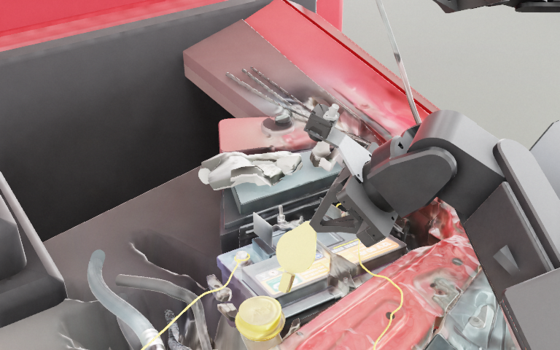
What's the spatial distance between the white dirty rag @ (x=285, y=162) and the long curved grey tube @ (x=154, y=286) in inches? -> 10.8 inches
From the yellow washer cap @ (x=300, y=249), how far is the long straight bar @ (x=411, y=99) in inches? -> 12.8 inches
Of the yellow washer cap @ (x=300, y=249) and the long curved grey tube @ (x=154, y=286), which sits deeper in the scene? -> the long curved grey tube
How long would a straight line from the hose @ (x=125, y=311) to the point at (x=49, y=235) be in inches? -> 27.9 inches
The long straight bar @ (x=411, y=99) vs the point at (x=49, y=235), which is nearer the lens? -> the long straight bar @ (x=411, y=99)
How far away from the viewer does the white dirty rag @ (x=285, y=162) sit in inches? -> 43.4 inches
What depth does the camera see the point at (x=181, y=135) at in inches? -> 65.4 inches
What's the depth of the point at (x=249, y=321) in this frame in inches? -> 32.3 inches
